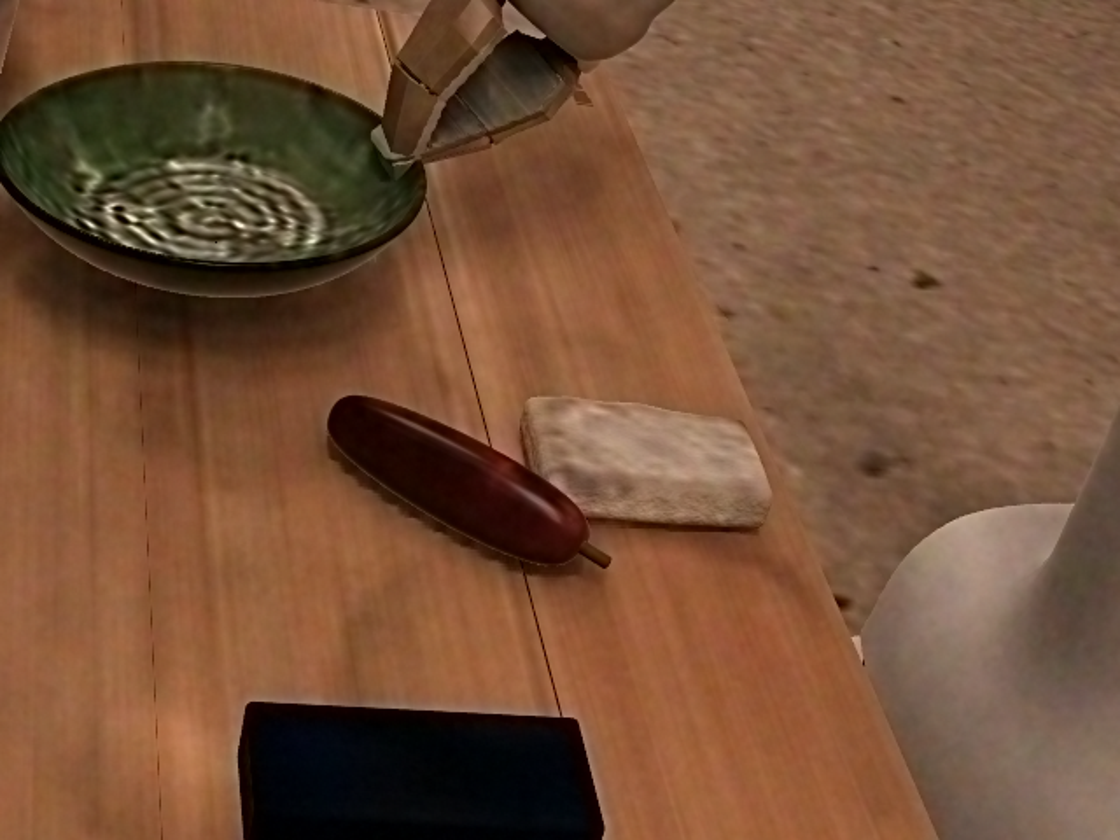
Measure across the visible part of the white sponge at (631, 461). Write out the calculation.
True size ≈ 10.9 cm
Endpoints: (526, 452), (764, 473)
Apparent size = √((764 - 526)² + (473 - 452)²) = 239 px
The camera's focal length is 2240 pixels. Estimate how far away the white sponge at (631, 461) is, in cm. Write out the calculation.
Depth = focal length · true size / apparent size = 2240 · 10.9 / 239 = 102.2 cm
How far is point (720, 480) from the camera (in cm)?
100.7
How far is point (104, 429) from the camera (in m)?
0.97
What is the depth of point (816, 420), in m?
2.00
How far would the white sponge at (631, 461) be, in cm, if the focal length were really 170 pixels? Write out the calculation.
Depth = focal length · true size / apparent size = 170 · 10.9 / 239 = 7.8 cm
